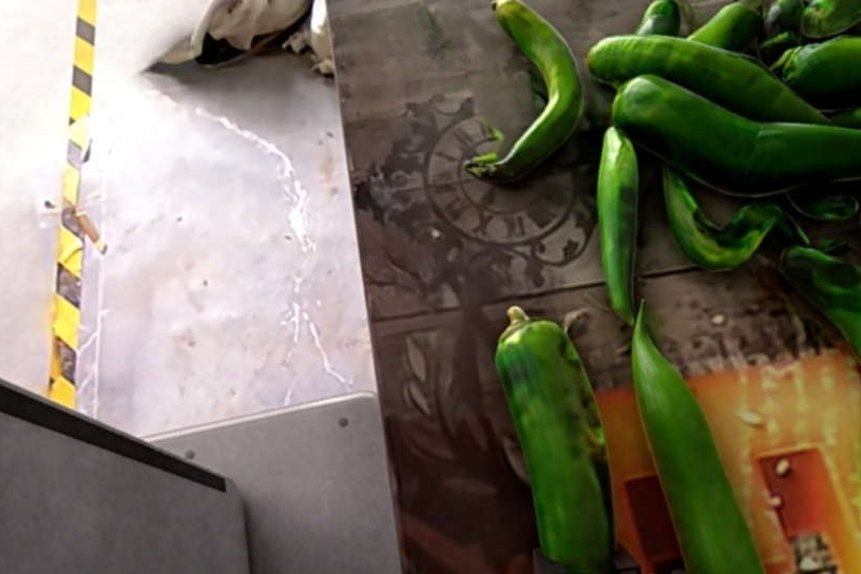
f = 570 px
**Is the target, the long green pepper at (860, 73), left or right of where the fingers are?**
right

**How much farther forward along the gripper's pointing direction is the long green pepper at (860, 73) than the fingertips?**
7.2 centimetres

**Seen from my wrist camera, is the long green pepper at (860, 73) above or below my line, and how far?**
up by 19.4 centimetres

